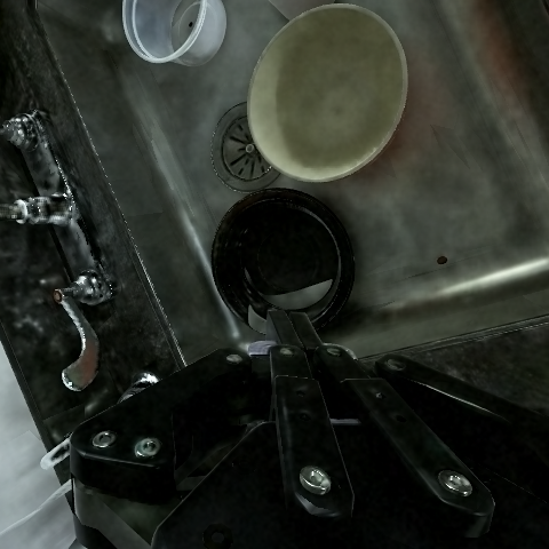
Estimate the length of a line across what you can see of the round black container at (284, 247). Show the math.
Physical size ≈ 18.2 cm
Opposite edges: (210, 256), (354, 261)
Apparent size = √((354 - 210)² + (261 - 256)²) = 144 px
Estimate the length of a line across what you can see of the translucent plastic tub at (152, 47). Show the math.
Physical size ≈ 12.3 cm
Opposite edges: (124, 33), (225, 33)
Apparent size = 225 - 124 = 101 px
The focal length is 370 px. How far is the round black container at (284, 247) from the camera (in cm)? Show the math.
Distance = focal length · physical size / apparent size = 370 · 18.2 / 144 = 46.8 cm
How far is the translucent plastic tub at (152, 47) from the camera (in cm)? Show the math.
Distance = focal length · physical size / apparent size = 370 · 12.3 / 101 = 45.1 cm
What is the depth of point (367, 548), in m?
0.061
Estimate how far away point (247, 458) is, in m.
0.079
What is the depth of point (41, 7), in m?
0.445
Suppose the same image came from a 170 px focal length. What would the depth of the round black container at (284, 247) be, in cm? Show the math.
Distance = focal length · physical size / apparent size = 170 · 18.2 / 144 = 21.5 cm
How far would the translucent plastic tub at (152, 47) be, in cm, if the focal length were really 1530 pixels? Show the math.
Distance = focal length · physical size / apparent size = 1530 · 12.3 / 101 = 186.3 cm
